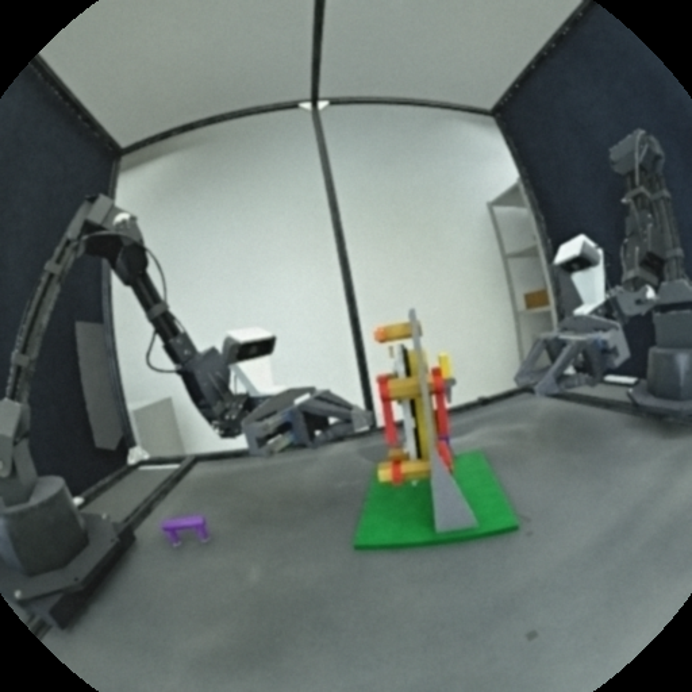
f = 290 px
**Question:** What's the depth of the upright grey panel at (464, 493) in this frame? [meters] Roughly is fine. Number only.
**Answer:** 0.30

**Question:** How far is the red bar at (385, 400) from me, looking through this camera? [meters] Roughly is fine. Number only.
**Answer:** 0.27

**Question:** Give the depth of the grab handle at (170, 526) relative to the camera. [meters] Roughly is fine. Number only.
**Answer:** 0.26

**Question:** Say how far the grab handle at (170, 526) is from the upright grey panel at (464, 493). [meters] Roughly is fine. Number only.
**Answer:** 0.36

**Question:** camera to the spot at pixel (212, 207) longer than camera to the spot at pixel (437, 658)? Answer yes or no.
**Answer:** yes

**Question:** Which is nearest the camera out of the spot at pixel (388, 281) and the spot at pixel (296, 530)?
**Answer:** spot at pixel (296, 530)

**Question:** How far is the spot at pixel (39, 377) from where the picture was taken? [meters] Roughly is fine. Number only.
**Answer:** 0.32

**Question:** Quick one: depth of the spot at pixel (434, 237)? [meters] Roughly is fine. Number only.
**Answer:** 1.81

